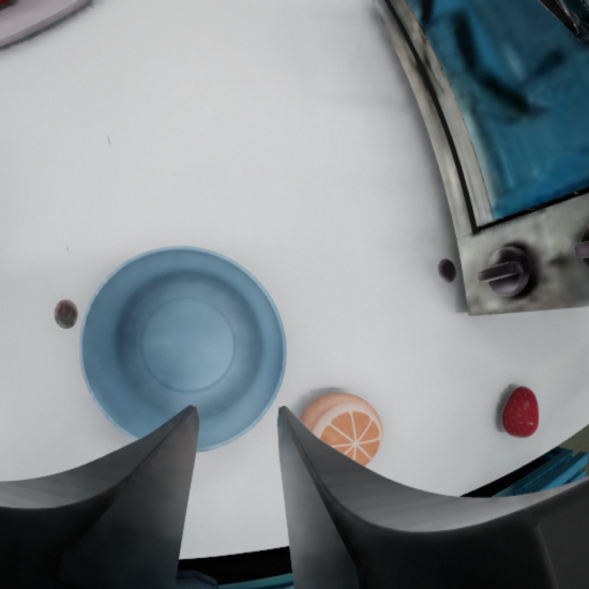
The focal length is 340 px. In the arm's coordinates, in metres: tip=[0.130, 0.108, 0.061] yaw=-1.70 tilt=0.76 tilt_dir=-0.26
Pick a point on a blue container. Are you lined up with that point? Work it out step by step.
Blue container: pixel (190, 350)
Spot straight below the gripper: (225, 376)
Gap right in the picture ≈ -0.023 m
Gap up in the picture ≈ 0.017 m
Picture right, in the arm's axes = (cos(yaw), sin(yaw)) = (cos(-1.70), sin(-1.70)) = (-0.129, -0.992)
Picture up, in the arm's axes = (-sin(yaw), cos(yaw)) = (0.992, -0.129)
Move = gap right × picture right + gap up × picture up = -0.023 × (-0.129, -0.992) + 0.017 × (0.992, -0.129) = (0.020, 0.021) m
Goal = tip + move = (0.130, 0.108) + (0.020, 0.021) = (0.150, 0.129) m
Length of the move = √(0.020² + 0.021²) = 0.029 m
Lined up (within 0.02 m)? 0.029 ≥ 0.02, so no
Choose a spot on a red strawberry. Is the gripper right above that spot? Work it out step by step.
Red strawberry: pixel (525, 418)
Spot straight below the gripper: (225, 376)
Gap right in the picture ≈ 0.258 m
Gap up in the picture ≈ -0.053 m
Picture right, in the arm's axes = (cos(yaw), sin(yaw)) = (cos(-1.70), sin(-1.70)) = (-0.129, -0.992)
Picture up, in the arm's axes = (-sin(yaw), cos(yaw)) = (0.992, -0.129)
Move = gap right × picture right + gap up × picture up = 0.258 × (-0.129, -0.992) + (-0.053) × (0.992, -0.129) = (-0.086, -0.249) m
Goal = tip + move = (0.130, 0.108) + (-0.086, -0.249) = (0.044, -0.141) m
Length of the move = √((-0.086)² + (-0.249)²) = 0.263 m
Lined up (within 0.02 m)? 0.263 ≥ 0.02, so no
